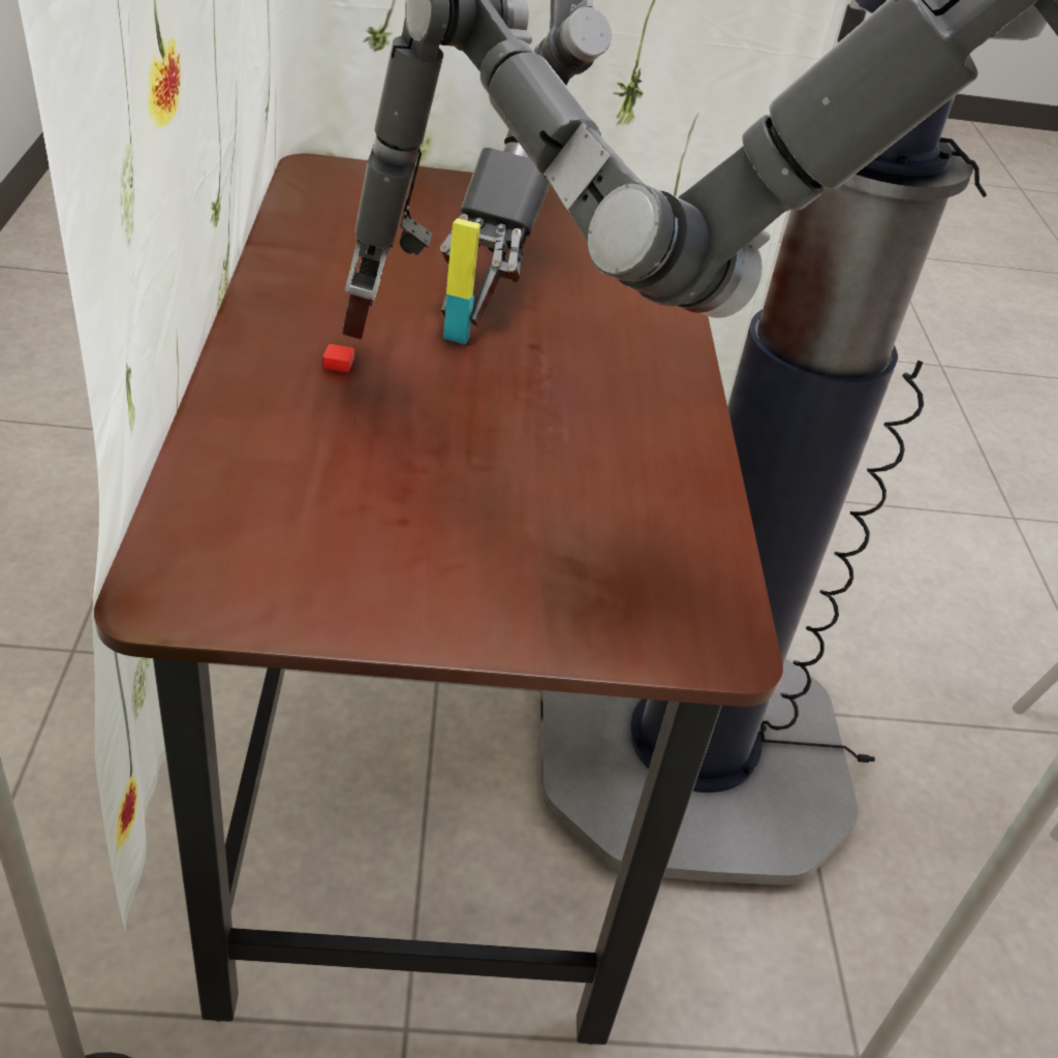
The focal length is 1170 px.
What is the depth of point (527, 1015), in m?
1.54
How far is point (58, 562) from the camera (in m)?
2.07
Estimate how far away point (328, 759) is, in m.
1.81
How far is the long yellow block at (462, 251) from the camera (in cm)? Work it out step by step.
True size ≈ 9.0 cm
Opposite edges: (458, 297), (466, 221)
Apparent size = √((466 − 458)² + (297 − 221)²) = 76 px
Depth = focal length × true size ÷ apparent size = 1170 × 9.0 ÷ 76 = 138.6 cm
